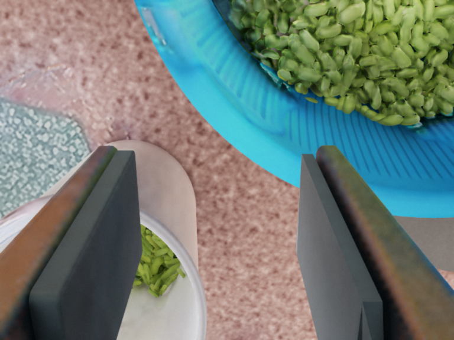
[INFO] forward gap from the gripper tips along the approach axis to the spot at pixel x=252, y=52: 13 inches.
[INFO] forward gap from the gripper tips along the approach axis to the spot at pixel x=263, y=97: 11 inches.
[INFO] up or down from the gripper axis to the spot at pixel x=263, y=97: Move the gripper down.
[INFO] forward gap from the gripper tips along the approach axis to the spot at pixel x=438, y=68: 13 inches.
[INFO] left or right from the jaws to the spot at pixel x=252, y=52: Right.
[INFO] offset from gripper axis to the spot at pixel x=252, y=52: Right by 1 inch, then down by 1 inch.
